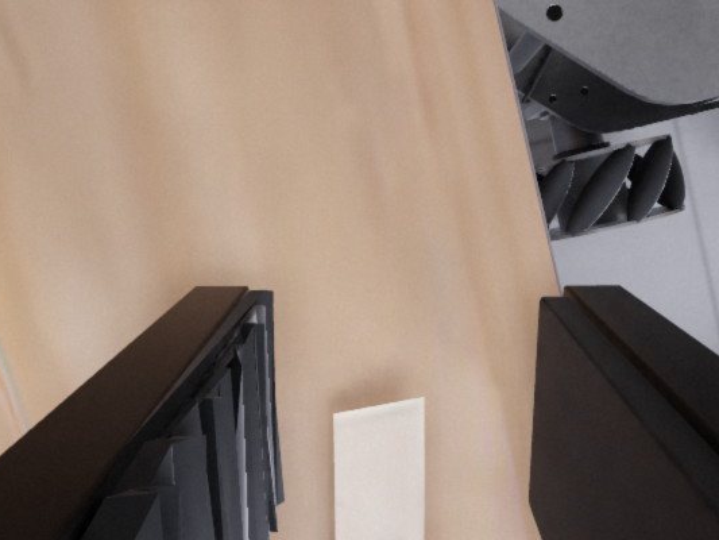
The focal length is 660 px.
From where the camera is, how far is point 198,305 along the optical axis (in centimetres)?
7.1

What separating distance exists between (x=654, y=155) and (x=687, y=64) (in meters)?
0.15

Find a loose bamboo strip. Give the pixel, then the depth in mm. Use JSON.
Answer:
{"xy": [390, 454], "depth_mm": 94}

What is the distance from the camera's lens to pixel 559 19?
50.6 cm

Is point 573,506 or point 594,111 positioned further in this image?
point 594,111

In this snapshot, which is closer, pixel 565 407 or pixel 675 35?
pixel 565 407

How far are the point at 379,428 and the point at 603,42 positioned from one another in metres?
0.49

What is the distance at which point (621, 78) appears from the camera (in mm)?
507

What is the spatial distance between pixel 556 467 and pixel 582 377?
0.01 metres

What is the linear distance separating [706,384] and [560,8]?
20.30 inches

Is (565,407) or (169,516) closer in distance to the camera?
(169,516)

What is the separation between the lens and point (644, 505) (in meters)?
0.05

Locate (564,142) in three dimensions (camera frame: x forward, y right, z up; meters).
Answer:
(0.702, 0.216, 0.134)

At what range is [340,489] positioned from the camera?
96 millimetres

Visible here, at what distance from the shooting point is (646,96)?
1.664 feet

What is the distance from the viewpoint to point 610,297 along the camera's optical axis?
2.83 inches

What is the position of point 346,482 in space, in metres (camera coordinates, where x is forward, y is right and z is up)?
(0.096, -0.002, -0.031)

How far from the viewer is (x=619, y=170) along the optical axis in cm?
62.7
